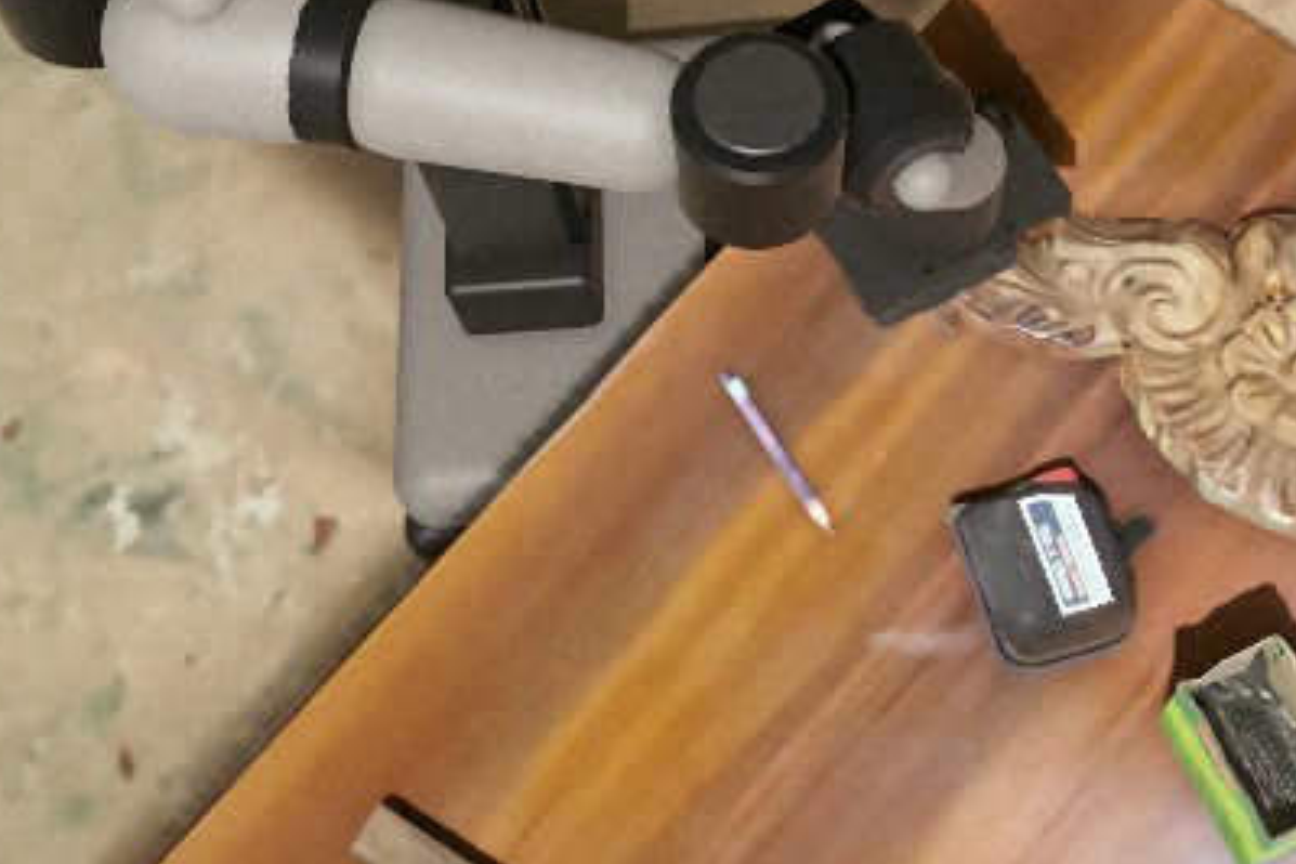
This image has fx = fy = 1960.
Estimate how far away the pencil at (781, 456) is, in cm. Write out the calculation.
Actual size ≈ 9.9 cm
Edge pixels: (724, 371), (834, 535)
Apparent size = sqrt((834 - 724)^2 + (535 - 371)^2) = 197 px
Depth = focal length * actual size / apparent size = 1960 * 9.9 / 197 = 98.5 cm
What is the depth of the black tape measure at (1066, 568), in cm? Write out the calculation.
Actual size ≈ 8.9 cm
Edge pixels: (1035, 477), (1097, 658)
Apparent size = sqrt((1097 - 1035)^2 + (658 - 477)^2) = 191 px
Depth = focal length * actual size / apparent size = 1960 * 8.9 / 191 = 91.3 cm
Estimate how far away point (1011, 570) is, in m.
0.895
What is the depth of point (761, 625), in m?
0.929
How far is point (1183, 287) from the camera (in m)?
0.951
